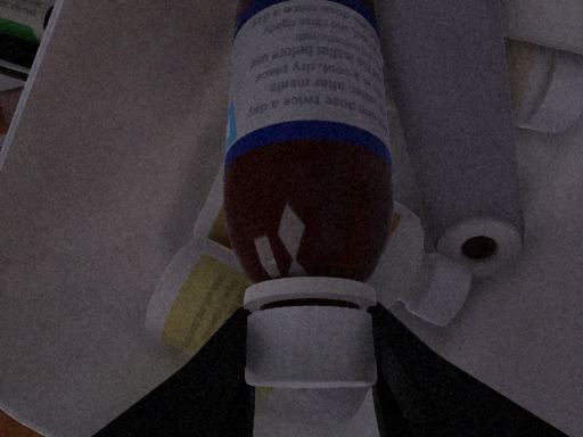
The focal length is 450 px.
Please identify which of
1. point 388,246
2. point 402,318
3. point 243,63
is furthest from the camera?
point 402,318

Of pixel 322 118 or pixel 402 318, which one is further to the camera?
pixel 402 318

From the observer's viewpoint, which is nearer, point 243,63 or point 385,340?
point 385,340

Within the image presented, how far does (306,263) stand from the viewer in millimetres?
98

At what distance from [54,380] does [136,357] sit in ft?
0.088

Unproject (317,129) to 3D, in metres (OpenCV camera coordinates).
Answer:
(0.006, -0.020, 0.102)

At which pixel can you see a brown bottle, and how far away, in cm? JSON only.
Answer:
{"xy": [293, 65], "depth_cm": 10.9}

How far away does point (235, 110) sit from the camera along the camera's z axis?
4.58 inches

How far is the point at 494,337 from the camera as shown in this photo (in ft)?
0.540

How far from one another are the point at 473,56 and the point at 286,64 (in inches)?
2.39

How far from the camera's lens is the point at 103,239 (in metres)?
0.156

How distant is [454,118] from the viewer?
0.146 metres

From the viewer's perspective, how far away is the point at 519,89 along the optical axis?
5.84 inches

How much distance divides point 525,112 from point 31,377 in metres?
0.172

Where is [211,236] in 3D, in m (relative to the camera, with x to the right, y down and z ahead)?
(-0.031, 0.007, 0.171)

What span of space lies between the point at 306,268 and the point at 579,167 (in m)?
0.124

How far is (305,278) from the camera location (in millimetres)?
95

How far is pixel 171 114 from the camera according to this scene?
15.9 centimetres
